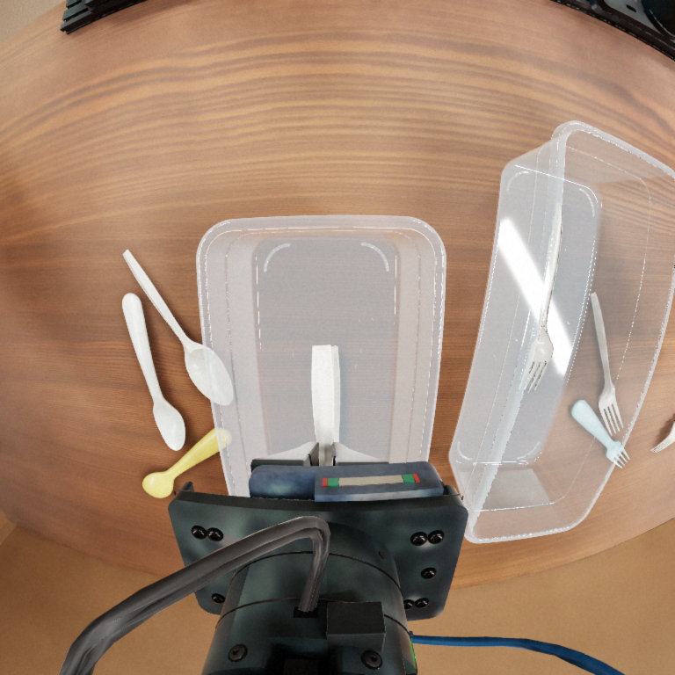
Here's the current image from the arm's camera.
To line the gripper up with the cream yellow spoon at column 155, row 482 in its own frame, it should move 195 mm to the left and 108 mm down.
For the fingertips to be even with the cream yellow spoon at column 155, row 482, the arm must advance 110 mm.
